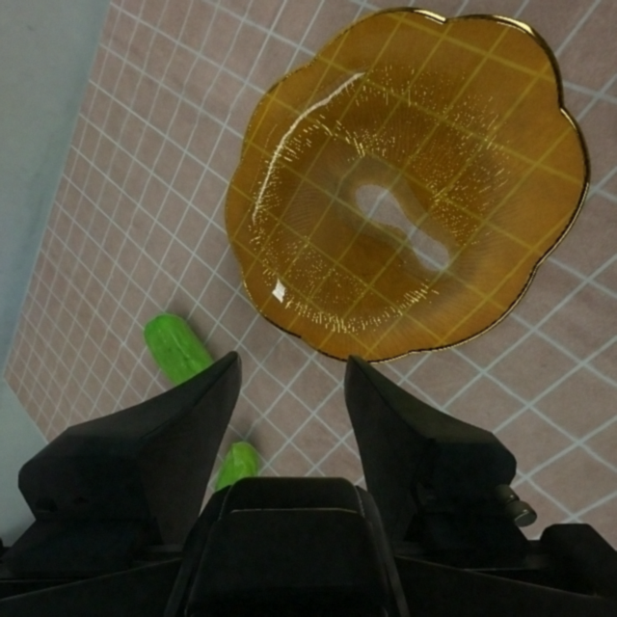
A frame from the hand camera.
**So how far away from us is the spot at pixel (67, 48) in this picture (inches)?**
10.8 inches.

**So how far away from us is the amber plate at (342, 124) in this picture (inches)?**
7.3 inches.

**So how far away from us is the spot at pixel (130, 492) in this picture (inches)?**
1.7 inches.

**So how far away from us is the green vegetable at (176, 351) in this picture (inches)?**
9.1 inches.

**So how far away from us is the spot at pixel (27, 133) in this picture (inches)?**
11.4 inches.

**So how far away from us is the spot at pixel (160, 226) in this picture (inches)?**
10.8 inches.

